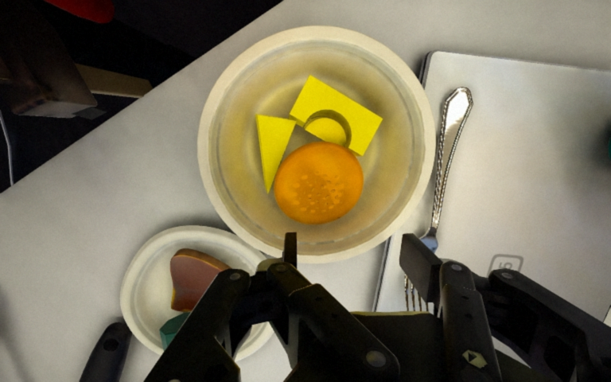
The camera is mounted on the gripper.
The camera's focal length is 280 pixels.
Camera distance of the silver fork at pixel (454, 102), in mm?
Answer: 210
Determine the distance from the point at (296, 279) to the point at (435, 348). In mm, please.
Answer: 52
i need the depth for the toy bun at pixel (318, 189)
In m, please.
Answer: 0.201
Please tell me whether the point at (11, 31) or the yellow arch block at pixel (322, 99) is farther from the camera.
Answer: yellow arch block at pixel (322, 99)
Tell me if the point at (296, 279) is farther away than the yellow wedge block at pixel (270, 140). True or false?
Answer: False.
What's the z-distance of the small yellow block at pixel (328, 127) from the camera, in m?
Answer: 0.203
